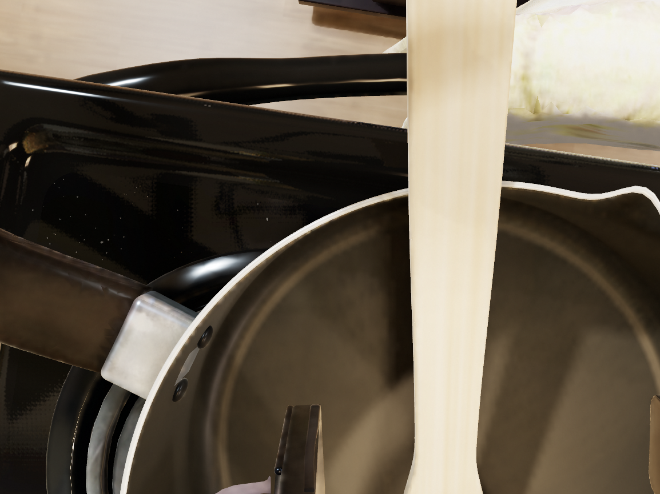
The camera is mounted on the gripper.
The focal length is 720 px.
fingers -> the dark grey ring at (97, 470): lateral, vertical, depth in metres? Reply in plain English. To get to the dark grey ring at (97, 470): 0.132 m left, 0.079 m down and 0.126 m forward.
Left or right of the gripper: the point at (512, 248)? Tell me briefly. From what I can see, right.
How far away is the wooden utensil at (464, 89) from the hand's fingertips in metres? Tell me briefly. I'd put it at 0.082 m.
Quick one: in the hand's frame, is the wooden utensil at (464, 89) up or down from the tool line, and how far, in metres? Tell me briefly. Go 0.075 m up.
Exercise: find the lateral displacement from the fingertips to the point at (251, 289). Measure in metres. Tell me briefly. Close to 0.067 m left.
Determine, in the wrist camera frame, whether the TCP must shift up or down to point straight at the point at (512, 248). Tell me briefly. Up, in the camera frame.
